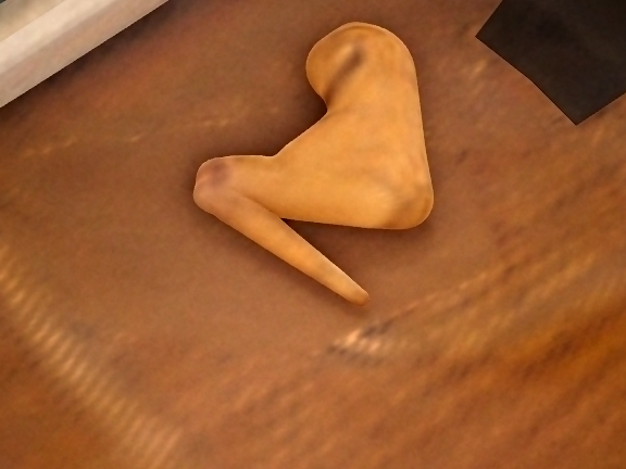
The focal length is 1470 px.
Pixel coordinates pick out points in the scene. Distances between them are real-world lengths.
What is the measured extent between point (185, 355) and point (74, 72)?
8.5 cm

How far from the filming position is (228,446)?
35.0cm

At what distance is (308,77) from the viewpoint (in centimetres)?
37.7

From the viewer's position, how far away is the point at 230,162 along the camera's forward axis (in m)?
0.36

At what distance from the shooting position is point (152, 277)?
367 millimetres

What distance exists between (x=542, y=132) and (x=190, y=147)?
0.09 meters

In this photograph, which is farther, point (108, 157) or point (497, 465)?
point (108, 157)

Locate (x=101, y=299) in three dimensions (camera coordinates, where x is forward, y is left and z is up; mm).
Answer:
(364, 52, -16)

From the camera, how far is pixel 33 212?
373mm

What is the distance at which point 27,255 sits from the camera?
368 mm

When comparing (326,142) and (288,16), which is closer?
(326,142)

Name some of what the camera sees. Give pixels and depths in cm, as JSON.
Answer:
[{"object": "orange toy", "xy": [370, 140], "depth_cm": 36.0}]

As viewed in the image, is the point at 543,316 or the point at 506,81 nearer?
the point at 543,316

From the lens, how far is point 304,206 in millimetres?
359

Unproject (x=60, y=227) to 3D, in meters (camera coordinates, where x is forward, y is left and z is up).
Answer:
(0.372, 0.064, 0.002)

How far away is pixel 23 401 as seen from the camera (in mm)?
353

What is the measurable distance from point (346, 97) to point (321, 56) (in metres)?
0.01

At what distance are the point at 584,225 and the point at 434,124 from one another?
4.7 centimetres
